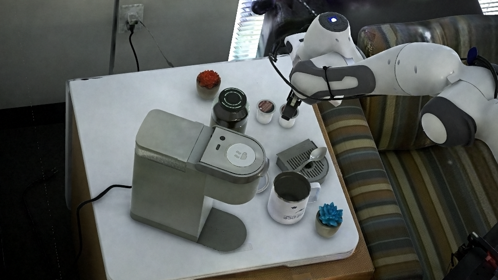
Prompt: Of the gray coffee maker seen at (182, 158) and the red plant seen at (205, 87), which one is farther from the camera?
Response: the red plant

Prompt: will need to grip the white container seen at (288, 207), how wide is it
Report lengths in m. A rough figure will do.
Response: about 0.1 m

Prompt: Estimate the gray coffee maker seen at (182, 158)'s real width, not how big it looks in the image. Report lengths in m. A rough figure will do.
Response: about 0.3 m

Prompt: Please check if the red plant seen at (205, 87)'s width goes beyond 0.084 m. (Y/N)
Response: N

